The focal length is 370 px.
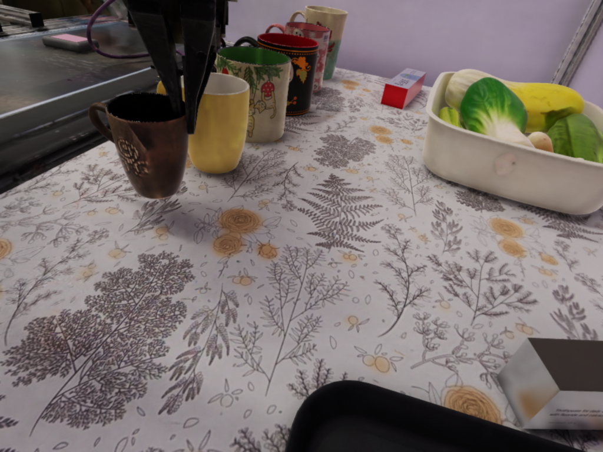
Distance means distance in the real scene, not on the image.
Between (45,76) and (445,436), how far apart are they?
2.618ft

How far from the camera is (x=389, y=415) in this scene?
0.230 m

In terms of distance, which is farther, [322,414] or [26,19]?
[26,19]

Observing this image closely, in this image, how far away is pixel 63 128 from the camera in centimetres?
51.3

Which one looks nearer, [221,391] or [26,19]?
[221,391]

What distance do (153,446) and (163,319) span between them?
0.091m

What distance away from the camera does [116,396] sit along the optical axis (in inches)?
9.07

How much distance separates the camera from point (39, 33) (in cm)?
91.2

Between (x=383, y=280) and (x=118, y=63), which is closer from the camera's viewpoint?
(x=383, y=280)

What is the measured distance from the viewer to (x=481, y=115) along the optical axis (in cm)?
55.6

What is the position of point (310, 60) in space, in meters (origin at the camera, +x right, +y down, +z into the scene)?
(0.015, -0.273, 0.605)

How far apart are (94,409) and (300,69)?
54.3 cm

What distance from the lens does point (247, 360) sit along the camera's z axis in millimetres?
261

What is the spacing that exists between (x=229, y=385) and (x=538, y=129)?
66.1 cm

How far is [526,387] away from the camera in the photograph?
24.4 centimetres

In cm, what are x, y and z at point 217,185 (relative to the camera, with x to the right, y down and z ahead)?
(-10.1, -4.9, 44.1)

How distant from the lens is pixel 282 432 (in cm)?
22.5

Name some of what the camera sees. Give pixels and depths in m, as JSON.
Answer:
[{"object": "dark grey block", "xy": [65, 40], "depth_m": 0.786}, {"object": "white tub", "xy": [461, 148], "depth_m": 0.475}, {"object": "small brown mug", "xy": [133, 124], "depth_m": 0.299}]
